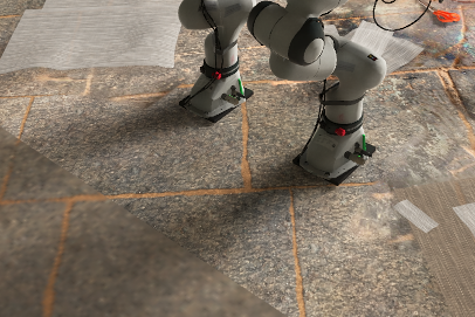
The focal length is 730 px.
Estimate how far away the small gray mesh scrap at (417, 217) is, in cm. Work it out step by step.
True span ≈ 12.5 cm
Endpoints: (398, 202), (432, 229)
Apparent span = √((432 - 398)² + (229 - 202)²) = 43 px
Depth = focal length · true span / apparent span = 730 · 12.5 / 43 = 212.2 cm
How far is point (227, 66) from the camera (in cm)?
246.3
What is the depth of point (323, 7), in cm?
180.6
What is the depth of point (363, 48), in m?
2.04
